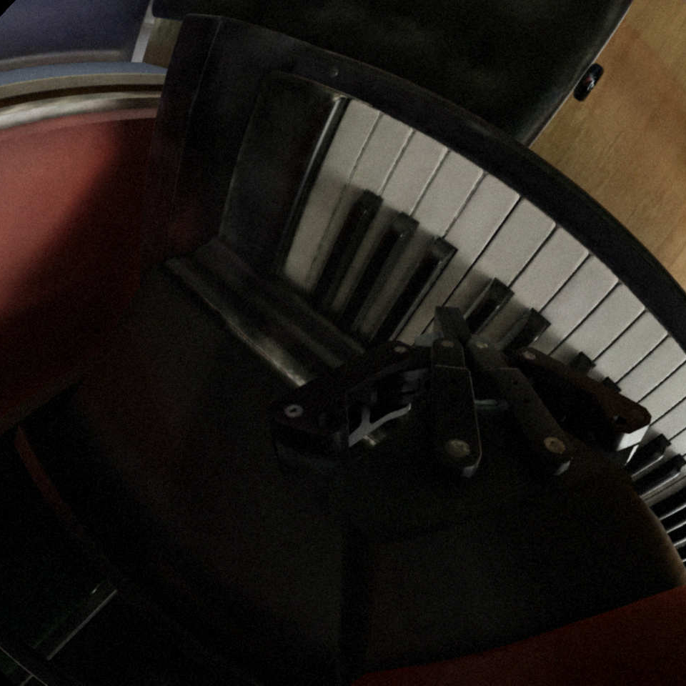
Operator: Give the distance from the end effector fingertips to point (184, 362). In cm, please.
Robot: 16.6
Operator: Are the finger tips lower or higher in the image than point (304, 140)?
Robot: lower
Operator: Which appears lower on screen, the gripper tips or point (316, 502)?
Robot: point (316, 502)
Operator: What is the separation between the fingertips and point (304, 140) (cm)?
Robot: 14.5
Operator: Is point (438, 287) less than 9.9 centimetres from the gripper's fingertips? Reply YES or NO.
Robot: YES
